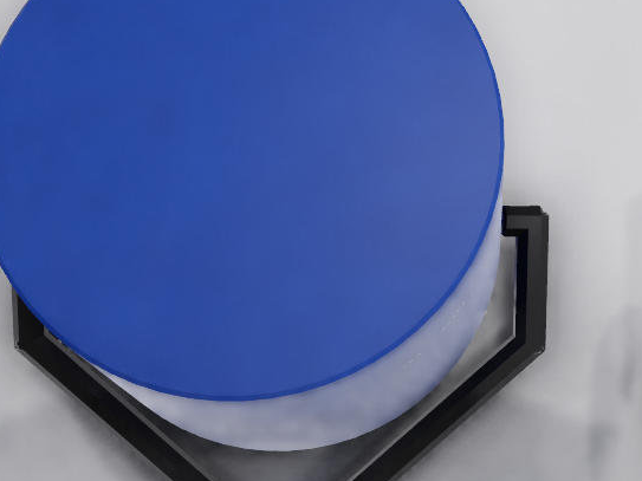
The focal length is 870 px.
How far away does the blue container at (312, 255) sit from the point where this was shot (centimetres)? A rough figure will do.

Approximately 6cm

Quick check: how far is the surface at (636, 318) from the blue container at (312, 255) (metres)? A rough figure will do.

Approximately 0.05m

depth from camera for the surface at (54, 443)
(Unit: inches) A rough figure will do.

Approximately 4in

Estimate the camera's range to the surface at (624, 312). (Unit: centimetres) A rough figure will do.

Approximately 9cm

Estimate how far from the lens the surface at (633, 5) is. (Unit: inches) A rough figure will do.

Approximately 4in

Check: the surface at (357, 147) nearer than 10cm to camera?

Yes

